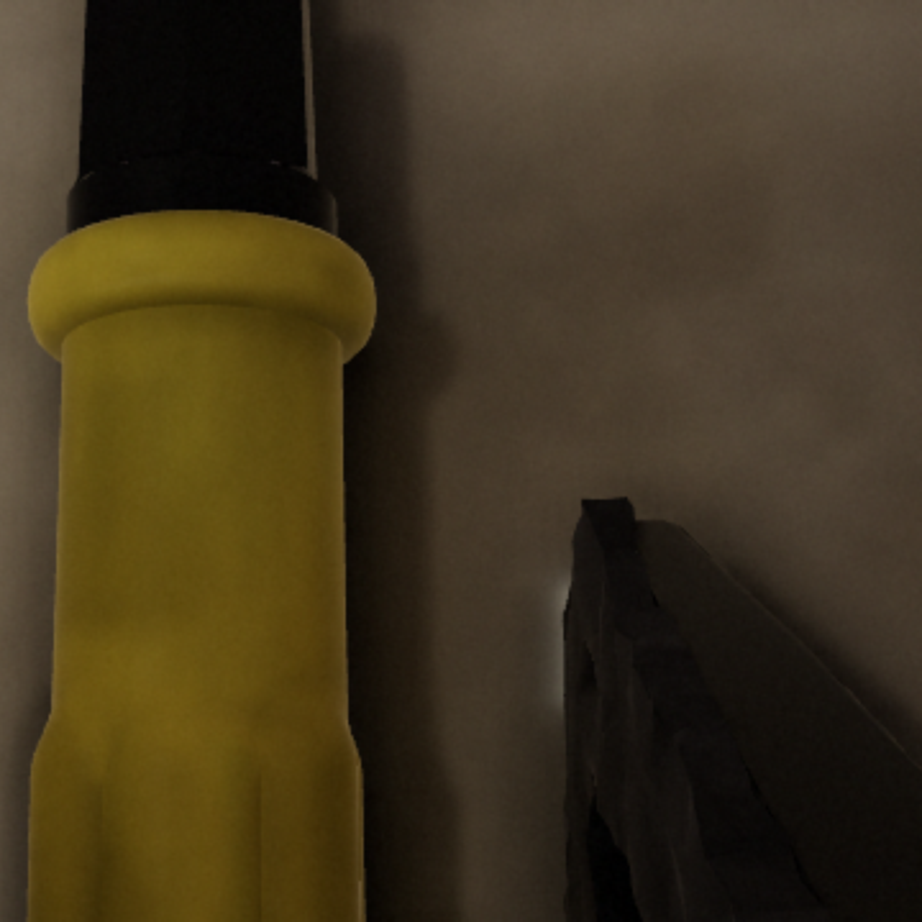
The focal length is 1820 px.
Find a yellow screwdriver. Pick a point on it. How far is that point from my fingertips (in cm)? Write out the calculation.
Where the fingertips would meet: at (211, 604), depth ≈ 8.9 cm
Yellow screwdriver: at (218, 190), depth ≈ 9.2 cm
Forward = object depth - fingertip depth = 9.2 - 8.9 = 0.3 cm
Right of the fingertips ≈ 0.0 cm
Down from the fingertips ≈ -2.1 cm
Distance = √(forward² + right² + down²) = √(0.3² + 0.0² + (-2.1)²) = 2.1 cm
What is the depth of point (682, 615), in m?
0.075
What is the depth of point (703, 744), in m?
0.063
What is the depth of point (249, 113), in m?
0.095
